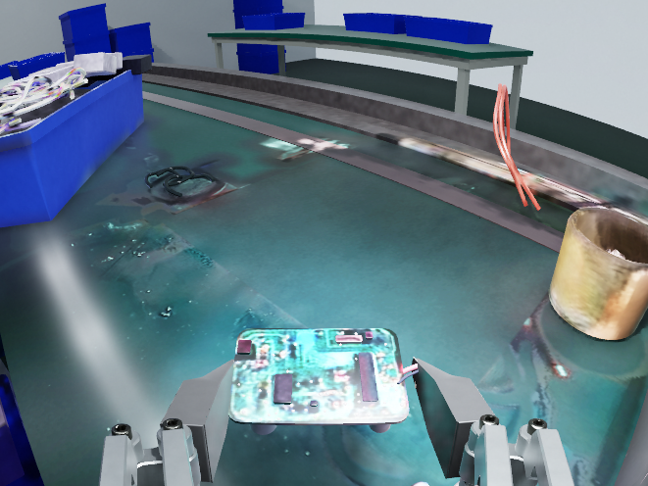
Which one is more in the foreground, the small green circuit board at pixel (316, 370) or the yellow hollow cylinder at pixel (611, 277)? Answer in a sentence.
The closer one is the small green circuit board.
Compared with pixel (145, 446), is pixel (31, 145) closer to the camera? Write 1 for yes and 0 for no.
0
please estimate depth for pixel (308, 345)
Answer in a sentence.
Pixel (308, 345) sits about 16.4 cm away.
Depth of pixel (56, 341) from the viewer? Answer in a sentence.
I'd estimate 26.0 cm.
Compare the depth of pixel (409, 187) and pixel (549, 438). Which is farther? Tell me briefly.
Farther: pixel (409, 187)
I'd like the distance from the camera to pixel (92, 318). Answer in a sentence.
Pixel (92, 318) sits about 28.1 cm away.
